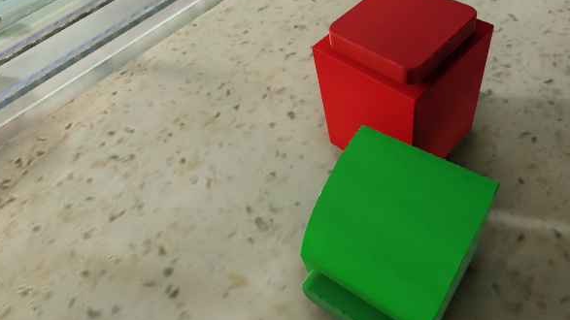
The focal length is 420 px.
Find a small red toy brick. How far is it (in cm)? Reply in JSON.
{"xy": [400, 40], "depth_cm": 9.3}
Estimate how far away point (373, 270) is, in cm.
8.4
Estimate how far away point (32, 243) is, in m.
0.12
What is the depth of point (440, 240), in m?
0.08
